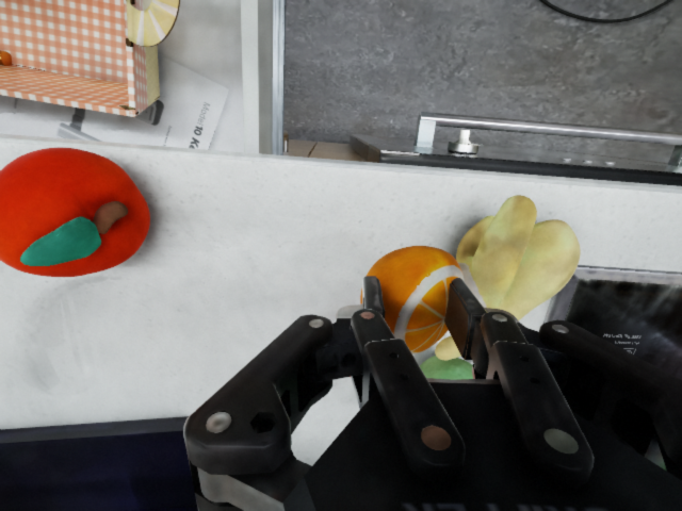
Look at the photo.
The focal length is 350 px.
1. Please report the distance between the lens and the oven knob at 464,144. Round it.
42 cm
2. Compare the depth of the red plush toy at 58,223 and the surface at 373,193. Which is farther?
The surface at 373,193
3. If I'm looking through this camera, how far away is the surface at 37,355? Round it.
30 cm
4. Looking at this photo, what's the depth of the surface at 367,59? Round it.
100 cm
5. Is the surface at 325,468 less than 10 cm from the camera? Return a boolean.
True
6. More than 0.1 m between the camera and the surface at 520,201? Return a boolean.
True
